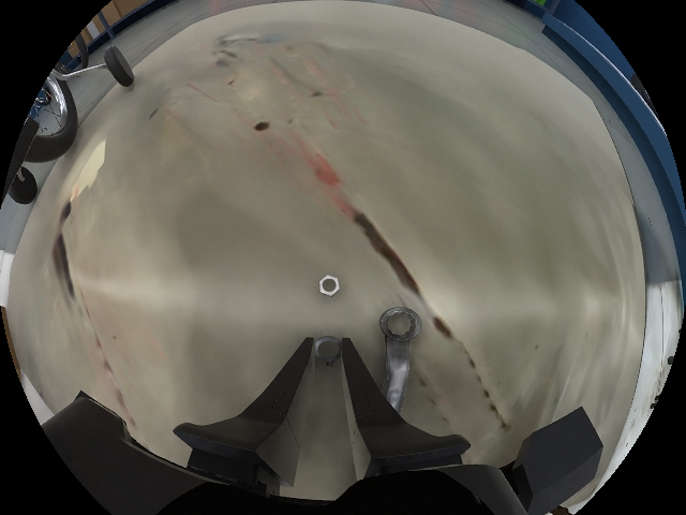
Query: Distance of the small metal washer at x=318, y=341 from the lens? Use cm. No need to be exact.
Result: 12 cm
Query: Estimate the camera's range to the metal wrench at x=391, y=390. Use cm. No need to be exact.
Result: 11 cm
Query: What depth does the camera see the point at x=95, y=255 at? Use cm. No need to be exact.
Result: 15 cm
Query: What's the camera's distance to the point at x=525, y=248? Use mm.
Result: 151 mm
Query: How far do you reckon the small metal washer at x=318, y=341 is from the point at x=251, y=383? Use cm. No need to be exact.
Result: 5 cm
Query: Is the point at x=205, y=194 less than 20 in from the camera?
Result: yes
